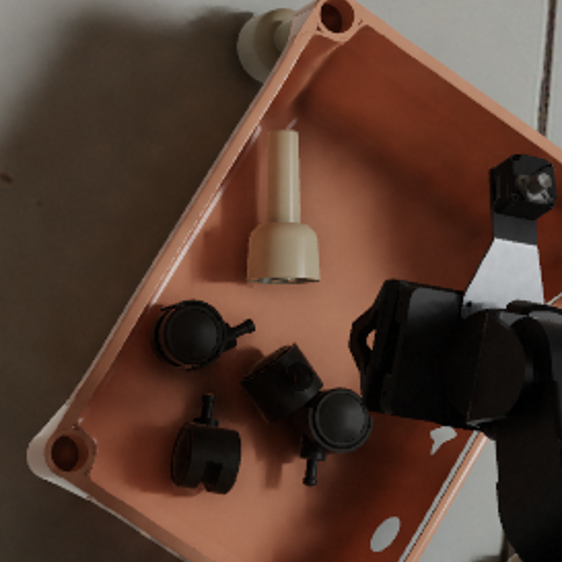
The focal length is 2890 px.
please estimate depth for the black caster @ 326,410 1.60 meters
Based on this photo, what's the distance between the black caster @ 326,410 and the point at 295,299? 0.07 meters
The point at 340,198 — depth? 1.65 meters
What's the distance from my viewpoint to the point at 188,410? 1.61 meters
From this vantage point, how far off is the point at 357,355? 1.51 meters
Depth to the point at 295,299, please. 1.64 meters
